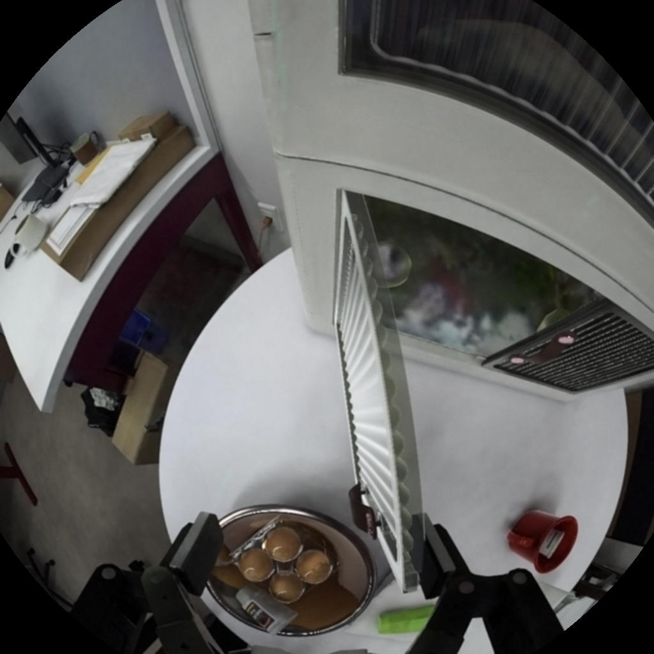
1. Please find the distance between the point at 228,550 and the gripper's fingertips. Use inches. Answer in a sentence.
Measured from the fingertips, the point at 228,550 is 10.0 inches away.
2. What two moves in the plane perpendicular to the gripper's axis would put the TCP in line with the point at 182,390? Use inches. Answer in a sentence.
The in-plane displacement from the gripper axis to the point at 182,390 amounts to 7.9 inches left and 0.8 inches down.
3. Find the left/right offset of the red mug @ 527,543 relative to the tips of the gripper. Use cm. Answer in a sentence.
Compared with the fingertips, the red mug @ 527,543 sits off to the side by 26.9 centimetres right.
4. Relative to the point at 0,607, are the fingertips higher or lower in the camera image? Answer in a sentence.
The fingertips are higher in the camera image.
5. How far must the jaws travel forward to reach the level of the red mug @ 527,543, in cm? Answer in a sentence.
The forward offset of the red mug @ 527,543 from the gripper's fingertips along the gripper's pointing direction is 7.3 centimetres.
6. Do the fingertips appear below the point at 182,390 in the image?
Yes.
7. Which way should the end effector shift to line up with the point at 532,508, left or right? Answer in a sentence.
From the hand's current position, the point at 532,508 is to the right.
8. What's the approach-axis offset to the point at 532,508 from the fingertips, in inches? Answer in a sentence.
The remaining forward travel before the fingers are even with the point at 532,508 is 5.5 inches.
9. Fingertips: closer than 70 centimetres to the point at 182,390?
yes
